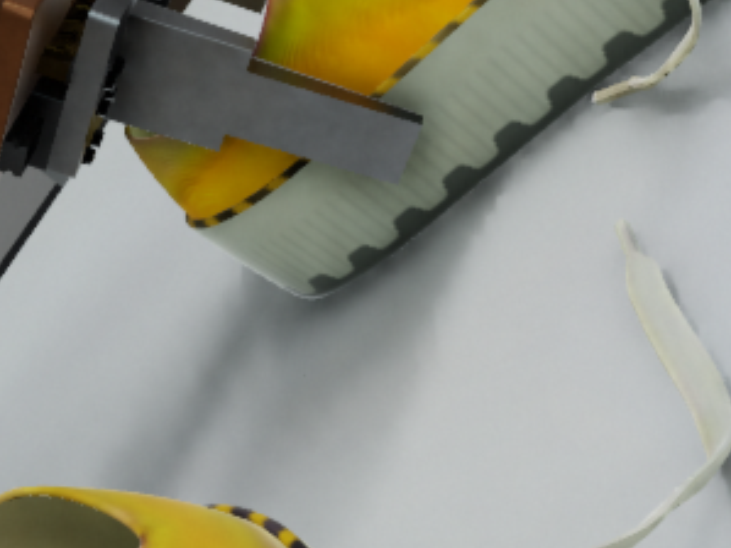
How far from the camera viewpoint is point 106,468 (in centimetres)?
40.8

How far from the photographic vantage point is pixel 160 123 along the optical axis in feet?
1.020

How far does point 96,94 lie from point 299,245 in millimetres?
75

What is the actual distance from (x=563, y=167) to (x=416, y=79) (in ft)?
0.124

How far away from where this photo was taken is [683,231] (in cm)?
24.9

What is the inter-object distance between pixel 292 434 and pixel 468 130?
0.078 m

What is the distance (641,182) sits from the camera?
0.273 m

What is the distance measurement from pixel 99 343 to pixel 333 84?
0.715ft

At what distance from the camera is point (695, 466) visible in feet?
0.673

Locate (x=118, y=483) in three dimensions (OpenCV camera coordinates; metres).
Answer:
(-0.066, 0.056, 0.392)

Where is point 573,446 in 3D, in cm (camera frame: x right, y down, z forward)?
(3.3, 2.8, 23.3)

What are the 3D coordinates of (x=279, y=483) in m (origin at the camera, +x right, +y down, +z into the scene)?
(-0.018, 0.044, 0.311)

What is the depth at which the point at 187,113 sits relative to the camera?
310 millimetres

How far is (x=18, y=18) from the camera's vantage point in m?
0.263

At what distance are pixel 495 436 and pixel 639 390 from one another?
34 millimetres

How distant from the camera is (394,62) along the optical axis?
1.031 feet

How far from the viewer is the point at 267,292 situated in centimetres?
40.0
